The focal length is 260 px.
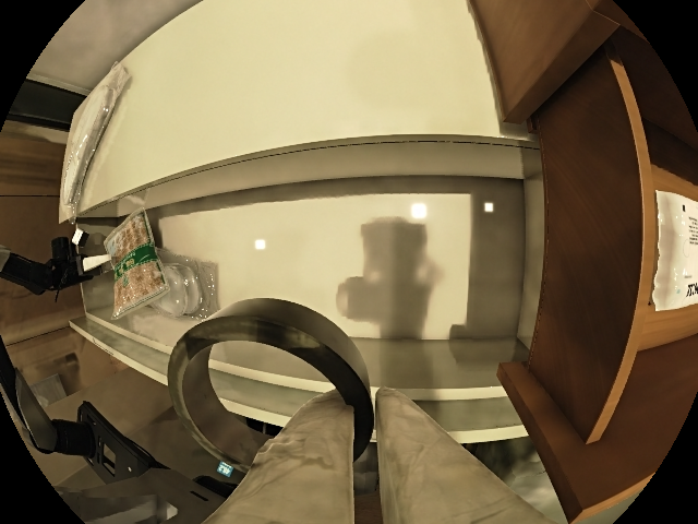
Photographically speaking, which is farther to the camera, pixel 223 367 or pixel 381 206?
pixel 381 206

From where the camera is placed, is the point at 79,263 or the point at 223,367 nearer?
the point at 223,367

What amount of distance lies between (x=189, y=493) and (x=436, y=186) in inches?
24.54

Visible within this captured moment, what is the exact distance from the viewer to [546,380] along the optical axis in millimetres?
128

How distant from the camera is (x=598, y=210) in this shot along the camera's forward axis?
0.089m

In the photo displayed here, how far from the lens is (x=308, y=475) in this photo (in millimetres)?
27

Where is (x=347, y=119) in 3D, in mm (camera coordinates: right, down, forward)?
(-1, -117, 188)

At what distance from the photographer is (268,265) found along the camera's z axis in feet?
1.438

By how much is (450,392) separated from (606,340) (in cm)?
20.2

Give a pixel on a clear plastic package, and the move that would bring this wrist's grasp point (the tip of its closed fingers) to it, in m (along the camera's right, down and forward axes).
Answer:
(92,128), offset (-0.463, -0.283, 0.175)

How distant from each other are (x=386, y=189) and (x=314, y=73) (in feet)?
0.725

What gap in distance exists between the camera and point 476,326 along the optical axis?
372 mm

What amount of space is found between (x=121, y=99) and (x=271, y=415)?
0.552m

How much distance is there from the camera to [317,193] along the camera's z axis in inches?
15.97

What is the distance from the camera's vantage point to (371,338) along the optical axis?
1.335ft

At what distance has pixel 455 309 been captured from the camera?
37.8 cm

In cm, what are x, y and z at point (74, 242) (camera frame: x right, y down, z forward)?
(-66.1, -4.6, 36.0)

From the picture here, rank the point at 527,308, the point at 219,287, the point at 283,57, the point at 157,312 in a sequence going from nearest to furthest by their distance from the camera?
the point at 283,57, the point at 527,308, the point at 219,287, the point at 157,312

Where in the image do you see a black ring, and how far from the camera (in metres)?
[308, 344], 0.055 metres
